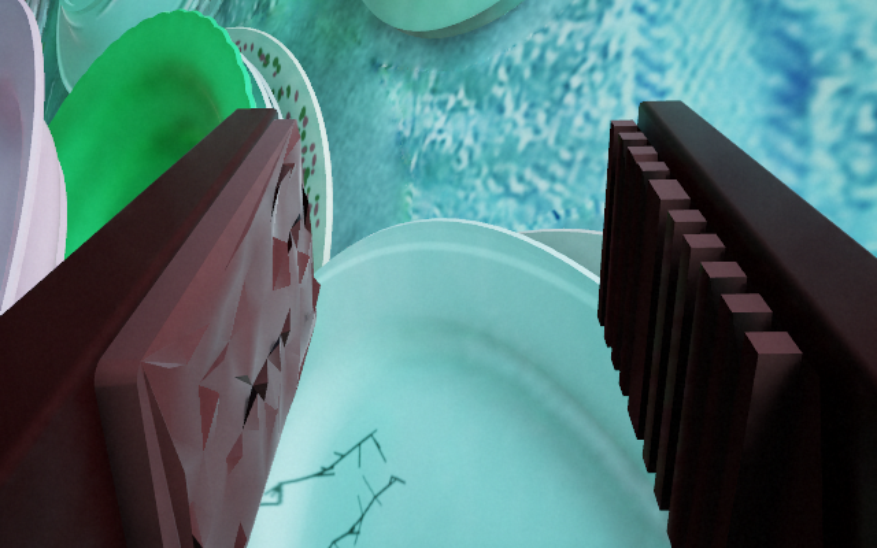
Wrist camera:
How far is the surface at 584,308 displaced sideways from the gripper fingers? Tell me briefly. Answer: Best guess: 29 millimetres right.
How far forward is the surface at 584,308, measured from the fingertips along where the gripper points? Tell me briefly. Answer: Estimated 87 millimetres.
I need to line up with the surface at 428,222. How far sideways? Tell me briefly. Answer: Something like 7 millimetres left.
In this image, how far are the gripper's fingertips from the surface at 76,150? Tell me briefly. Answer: About 371 millimetres straight-line.
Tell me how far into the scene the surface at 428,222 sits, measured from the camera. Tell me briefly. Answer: Looks like 225 millimetres.
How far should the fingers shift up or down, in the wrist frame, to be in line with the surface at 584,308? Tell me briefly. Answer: Moving 56 millimetres down aligns it.
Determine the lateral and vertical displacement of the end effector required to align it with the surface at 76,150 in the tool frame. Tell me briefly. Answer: It's 182 millimetres left and 91 millimetres down.
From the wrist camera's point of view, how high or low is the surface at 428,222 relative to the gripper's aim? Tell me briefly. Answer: You need 55 millimetres down.
